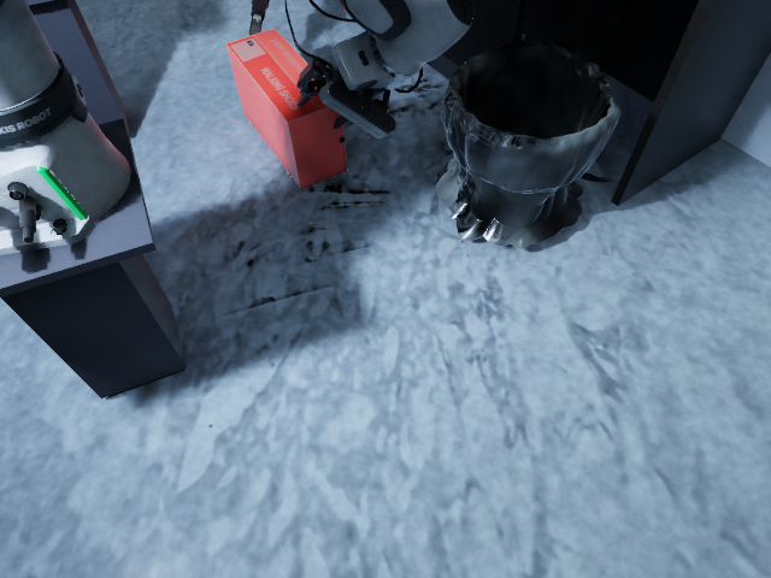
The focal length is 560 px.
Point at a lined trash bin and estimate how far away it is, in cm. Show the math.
Pixel: (501, 106)
Opposite edges: (522, 249), (535, 42)
Apparent size = sqrt((535 - 522)**2 + (249 - 42)**2) = 207 px
True size ~ 35.4 cm
Depth = focal length * true size / apparent size = 560 * 35.4 / 207 = 95.8 cm
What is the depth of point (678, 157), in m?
1.114
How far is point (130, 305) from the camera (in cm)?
72.7
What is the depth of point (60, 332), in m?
0.715
